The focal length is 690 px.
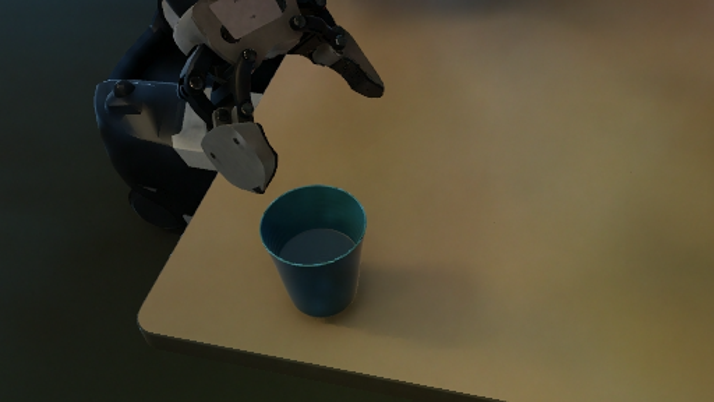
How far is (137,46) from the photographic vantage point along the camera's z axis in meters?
1.598

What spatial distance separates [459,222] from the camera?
60.6 cm

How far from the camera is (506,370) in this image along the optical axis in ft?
1.663

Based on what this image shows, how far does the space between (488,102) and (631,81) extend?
0.501 feet

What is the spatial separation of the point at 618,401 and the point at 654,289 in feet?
0.350

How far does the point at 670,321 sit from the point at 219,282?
1.171 feet

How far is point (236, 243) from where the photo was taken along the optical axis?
1.982 ft

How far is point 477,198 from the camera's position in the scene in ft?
2.046

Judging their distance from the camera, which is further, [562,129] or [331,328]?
[562,129]

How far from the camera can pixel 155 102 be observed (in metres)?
1.335

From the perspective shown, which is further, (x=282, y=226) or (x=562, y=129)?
(x=562, y=129)

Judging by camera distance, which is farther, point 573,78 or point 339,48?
point 573,78

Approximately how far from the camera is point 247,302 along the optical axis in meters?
0.561

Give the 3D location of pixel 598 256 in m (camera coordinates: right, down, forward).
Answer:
(0.200, 0.046, 0.573)

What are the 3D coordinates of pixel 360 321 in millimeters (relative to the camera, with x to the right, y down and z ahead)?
(3, 95, 543)

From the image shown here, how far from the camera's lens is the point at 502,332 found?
0.529 meters

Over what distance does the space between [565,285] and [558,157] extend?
0.490ft
